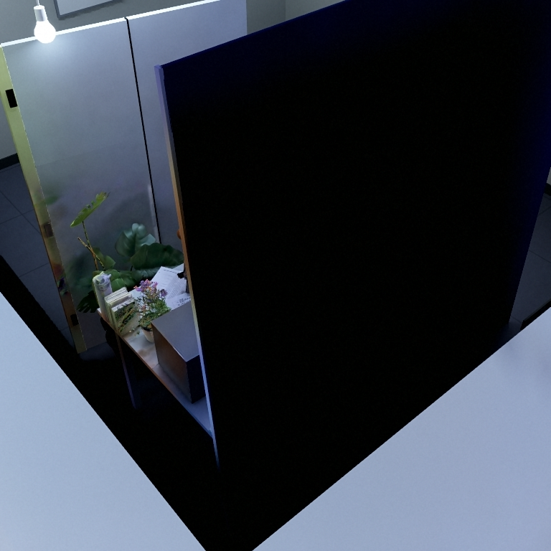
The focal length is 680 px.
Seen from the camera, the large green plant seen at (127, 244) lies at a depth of 3.44 m.
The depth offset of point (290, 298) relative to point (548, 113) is -0.63 m.
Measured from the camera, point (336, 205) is 2.33 m away.
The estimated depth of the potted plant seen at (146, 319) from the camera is 2.84 m.
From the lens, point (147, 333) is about 2.90 m away.
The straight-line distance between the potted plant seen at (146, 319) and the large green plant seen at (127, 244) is 0.73 m.
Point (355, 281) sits 2.65 m from the camera.
